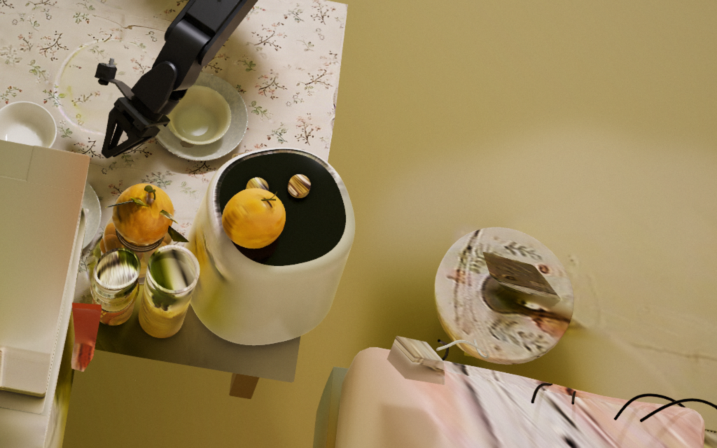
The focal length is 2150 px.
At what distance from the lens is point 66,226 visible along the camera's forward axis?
2.891 metres

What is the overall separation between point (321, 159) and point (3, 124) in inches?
22.64

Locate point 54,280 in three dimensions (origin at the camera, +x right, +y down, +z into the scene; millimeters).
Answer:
(-403, 75, 2855)

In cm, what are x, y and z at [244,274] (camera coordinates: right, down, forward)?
(-17.3, 7.6, 325.1)

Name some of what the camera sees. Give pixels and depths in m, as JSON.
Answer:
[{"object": "orange", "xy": [130, 218], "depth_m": 3.334}, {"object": "large citrus fruit", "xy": [266, 222], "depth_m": 3.182}]

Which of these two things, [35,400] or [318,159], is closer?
[35,400]

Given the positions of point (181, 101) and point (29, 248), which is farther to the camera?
point (181, 101)

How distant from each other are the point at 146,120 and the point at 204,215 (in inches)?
9.37

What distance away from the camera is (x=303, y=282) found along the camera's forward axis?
3.282 m

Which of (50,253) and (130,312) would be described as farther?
(130,312)

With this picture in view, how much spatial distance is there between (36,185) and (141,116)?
558 mm

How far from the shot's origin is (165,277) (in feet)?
10.877

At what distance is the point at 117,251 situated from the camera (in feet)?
10.935

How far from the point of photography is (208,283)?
3.362 metres

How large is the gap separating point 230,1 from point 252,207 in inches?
16.30

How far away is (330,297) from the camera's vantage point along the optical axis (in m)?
3.416

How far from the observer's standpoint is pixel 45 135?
357.0cm

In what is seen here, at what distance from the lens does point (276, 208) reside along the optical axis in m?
3.192
